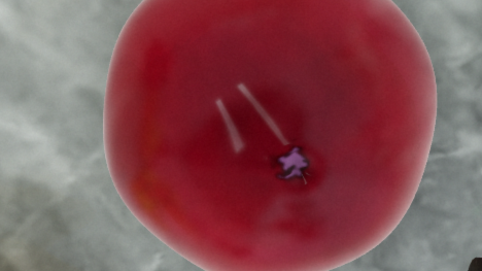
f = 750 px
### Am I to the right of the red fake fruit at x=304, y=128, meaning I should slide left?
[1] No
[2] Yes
[1]

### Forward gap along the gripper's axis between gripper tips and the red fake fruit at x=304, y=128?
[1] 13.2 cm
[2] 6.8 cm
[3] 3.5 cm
[3]

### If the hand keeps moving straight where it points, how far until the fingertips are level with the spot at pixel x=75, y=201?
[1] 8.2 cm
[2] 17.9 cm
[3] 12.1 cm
[1]

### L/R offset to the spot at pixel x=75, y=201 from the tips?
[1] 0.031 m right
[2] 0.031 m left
[2]

